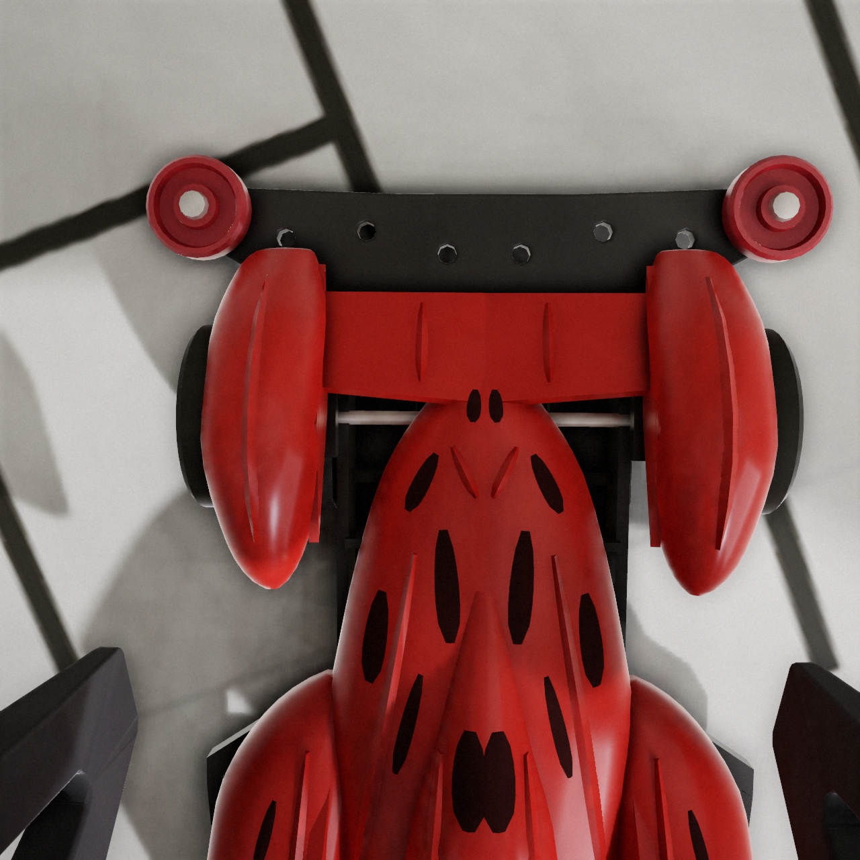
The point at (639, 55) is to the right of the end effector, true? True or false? True
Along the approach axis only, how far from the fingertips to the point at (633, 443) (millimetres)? 16 mm
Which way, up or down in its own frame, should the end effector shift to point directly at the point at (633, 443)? Up
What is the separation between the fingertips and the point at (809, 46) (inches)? 4.0 in
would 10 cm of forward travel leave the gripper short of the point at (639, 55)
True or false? False
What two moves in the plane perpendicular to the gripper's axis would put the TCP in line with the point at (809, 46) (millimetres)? 48 mm to the right, then 71 mm up
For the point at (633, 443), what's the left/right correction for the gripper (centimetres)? 2.3 cm to the right
